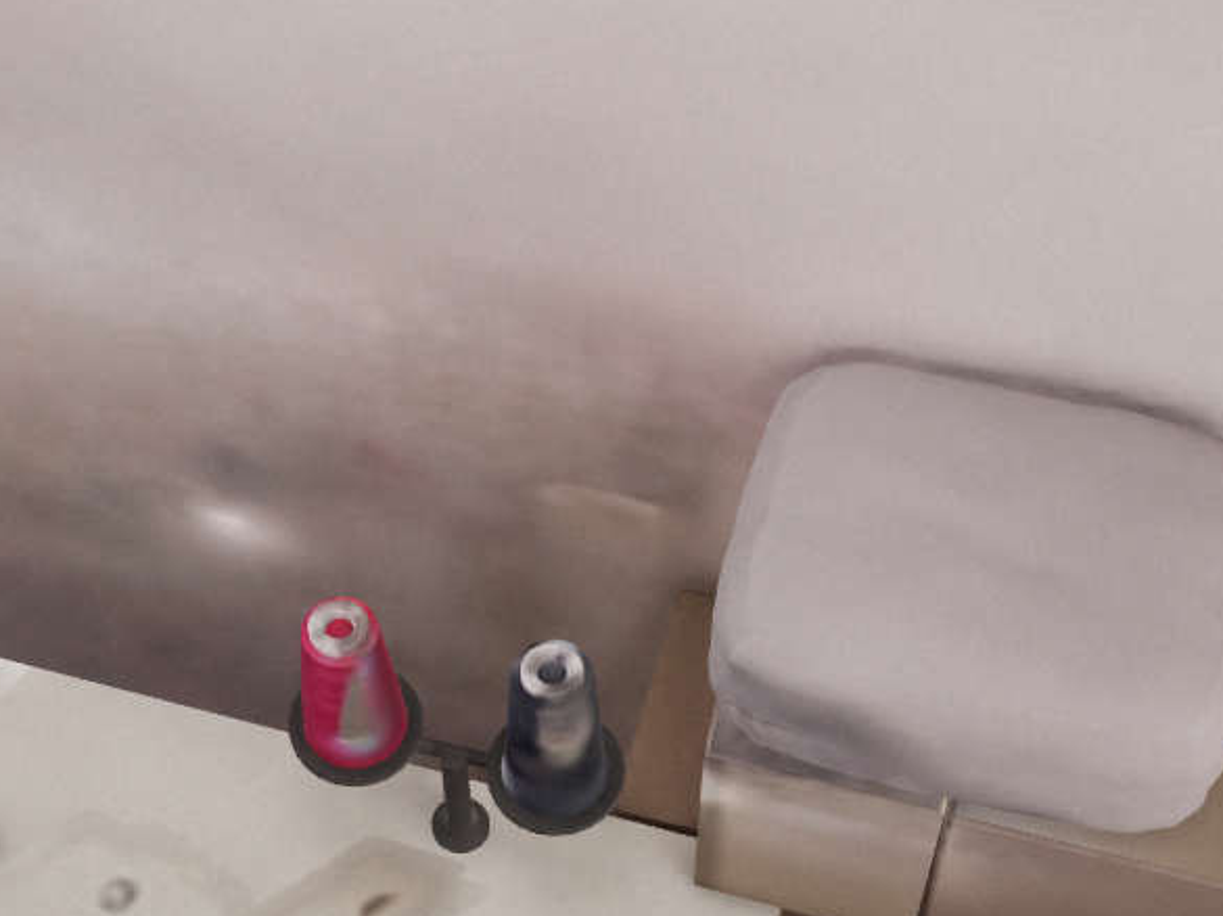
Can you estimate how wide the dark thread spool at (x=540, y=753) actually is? 0.05 metres
